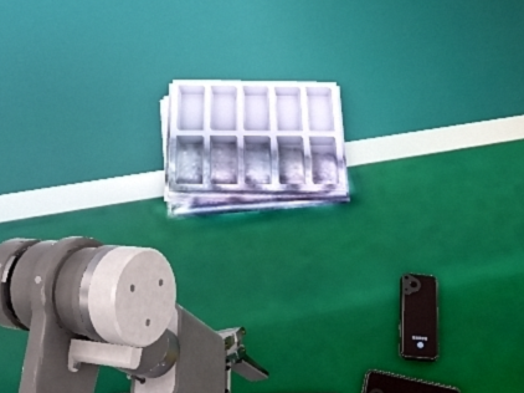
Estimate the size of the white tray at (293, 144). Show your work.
Real span ≈ 23.1 cm
Opposite edges: (166, 140), (343, 140)
Apparent span = 343 − 166 = 177 px
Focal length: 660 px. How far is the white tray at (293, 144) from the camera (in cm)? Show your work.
Depth = focal length × real span ÷ apparent span = 660 × 23.1 ÷ 177 = 86.1 cm
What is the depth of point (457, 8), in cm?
104.1
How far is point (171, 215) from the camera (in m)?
0.838
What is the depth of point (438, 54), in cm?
99.7
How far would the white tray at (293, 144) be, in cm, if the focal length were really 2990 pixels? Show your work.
Depth = focal length × real span ÷ apparent span = 2990 × 23.1 ÷ 177 = 390.2 cm
